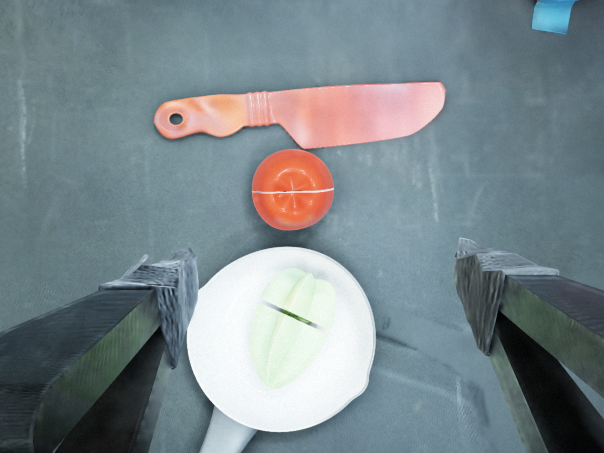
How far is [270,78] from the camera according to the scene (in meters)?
0.38

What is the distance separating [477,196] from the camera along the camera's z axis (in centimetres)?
38.2

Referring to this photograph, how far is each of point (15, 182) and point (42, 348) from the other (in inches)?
13.33

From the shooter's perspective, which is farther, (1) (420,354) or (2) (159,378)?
(1) (420,354)

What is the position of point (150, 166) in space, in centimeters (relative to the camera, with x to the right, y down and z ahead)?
(-10.5, -4.1, 38.2)

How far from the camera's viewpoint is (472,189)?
382 millimetres

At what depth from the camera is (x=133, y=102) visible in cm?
38.1

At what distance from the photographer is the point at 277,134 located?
38.1 cm

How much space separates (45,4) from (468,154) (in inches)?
12.20

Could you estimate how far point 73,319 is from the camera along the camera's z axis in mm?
100

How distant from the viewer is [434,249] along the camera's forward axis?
38.3 centimetres

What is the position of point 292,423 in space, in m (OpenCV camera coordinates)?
(-0.006, 0.129, 0.361)

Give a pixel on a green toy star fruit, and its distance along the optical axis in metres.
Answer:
(319,299), 0.353 metres

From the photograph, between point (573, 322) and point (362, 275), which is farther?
point (362, 275)

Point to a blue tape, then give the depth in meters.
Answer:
(556, 16), 0.378 meters

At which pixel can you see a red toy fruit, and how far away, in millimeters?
[297, 163], 334 millimeters

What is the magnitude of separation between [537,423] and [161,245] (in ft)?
1.02

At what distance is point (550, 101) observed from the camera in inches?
14.96

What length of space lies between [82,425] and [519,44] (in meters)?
0.37

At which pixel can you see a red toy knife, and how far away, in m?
(313, 110), 0.376 m

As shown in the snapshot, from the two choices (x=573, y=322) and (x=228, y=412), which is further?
(x=228, y=412)
